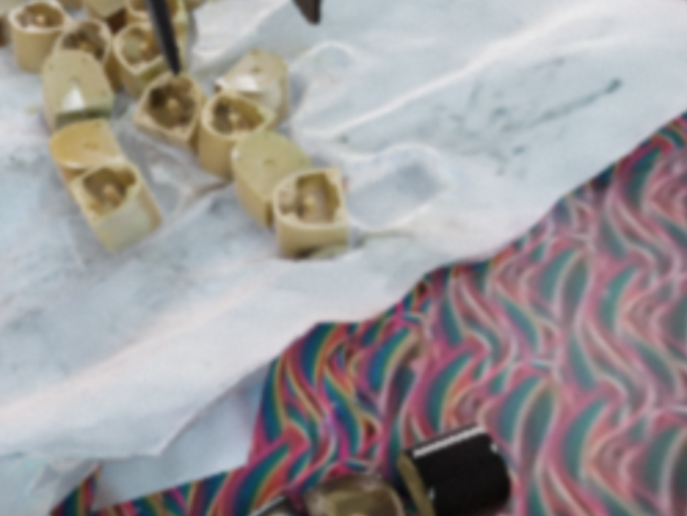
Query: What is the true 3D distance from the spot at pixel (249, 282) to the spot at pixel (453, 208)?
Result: approximately 14.6 centimetres
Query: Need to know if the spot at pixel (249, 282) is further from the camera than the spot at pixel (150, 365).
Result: yes
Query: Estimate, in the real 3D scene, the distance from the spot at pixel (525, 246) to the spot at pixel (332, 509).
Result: approximately 22.4 centimetres
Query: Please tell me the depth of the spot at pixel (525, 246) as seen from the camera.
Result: approximately 53.6 centimetres
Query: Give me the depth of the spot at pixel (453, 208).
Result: approximately 52.4 centimetres
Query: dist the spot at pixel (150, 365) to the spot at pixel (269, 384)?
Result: approximately 9.1 centimetres
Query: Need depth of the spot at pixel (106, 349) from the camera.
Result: approximately 47.4 centimetres
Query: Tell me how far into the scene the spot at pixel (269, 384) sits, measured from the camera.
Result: approximately 47.5 centimetres
